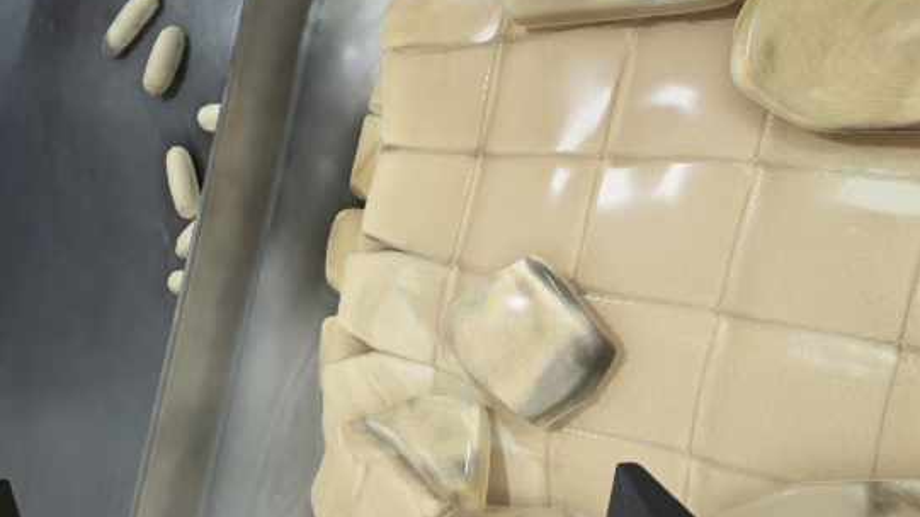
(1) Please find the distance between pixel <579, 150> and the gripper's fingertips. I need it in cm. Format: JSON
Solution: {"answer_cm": 17.7}
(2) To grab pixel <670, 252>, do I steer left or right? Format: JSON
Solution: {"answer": "right"}
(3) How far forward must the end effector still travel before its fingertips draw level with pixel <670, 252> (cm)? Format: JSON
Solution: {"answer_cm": 12.6}
